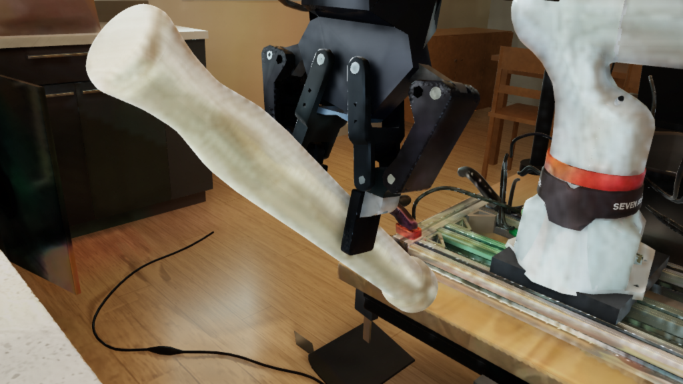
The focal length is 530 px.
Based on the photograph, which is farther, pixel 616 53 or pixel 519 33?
pixel 519 33

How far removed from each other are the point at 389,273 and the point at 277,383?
1412mm

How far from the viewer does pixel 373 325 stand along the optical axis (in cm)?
190.5

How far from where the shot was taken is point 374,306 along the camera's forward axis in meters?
0.824

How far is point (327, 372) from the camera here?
1.668 m

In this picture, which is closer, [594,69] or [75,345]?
[594,69]

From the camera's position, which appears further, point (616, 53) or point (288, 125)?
point (616, 53)

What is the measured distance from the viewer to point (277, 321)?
1.920m

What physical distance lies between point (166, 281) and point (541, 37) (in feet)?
6.164

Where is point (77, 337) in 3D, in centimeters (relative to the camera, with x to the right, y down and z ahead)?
(-90.1, 49.4, 179.6)

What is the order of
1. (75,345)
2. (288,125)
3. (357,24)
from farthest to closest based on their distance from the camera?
(75,345) → (288,125) → (357,24)

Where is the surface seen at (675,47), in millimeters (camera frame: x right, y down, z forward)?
(342, -149, 541)

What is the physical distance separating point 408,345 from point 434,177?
1.654 metres

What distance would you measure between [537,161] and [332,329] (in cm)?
100.5

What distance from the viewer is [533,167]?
86.1cm

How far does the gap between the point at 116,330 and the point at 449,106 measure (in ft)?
6.163

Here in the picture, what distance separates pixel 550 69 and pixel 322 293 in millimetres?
1615

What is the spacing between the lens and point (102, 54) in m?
0.189

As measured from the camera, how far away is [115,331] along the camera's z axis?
1831 millimetres

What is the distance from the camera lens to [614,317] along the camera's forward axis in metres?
0.632

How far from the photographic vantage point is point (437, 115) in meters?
0.239

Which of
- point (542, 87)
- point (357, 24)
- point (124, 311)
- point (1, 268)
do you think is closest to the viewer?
point (357, 24)

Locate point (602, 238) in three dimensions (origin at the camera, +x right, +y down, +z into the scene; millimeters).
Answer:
(315, 56, 637)
